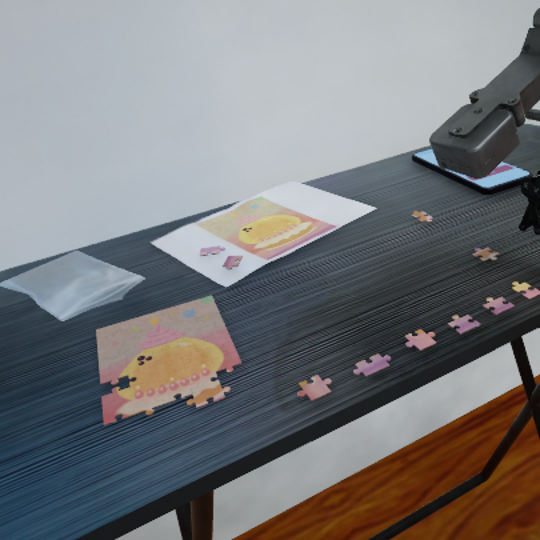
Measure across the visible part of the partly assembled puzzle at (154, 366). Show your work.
Real size ≈ 10.3 cm
Edge pixels: (100, 382), (233, 343)
Apparent size = sqrt((233 - 100)^2 + (382 - 343)^2) = 139 px
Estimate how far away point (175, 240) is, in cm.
62.2
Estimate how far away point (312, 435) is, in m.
0.38
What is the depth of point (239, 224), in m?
0.65
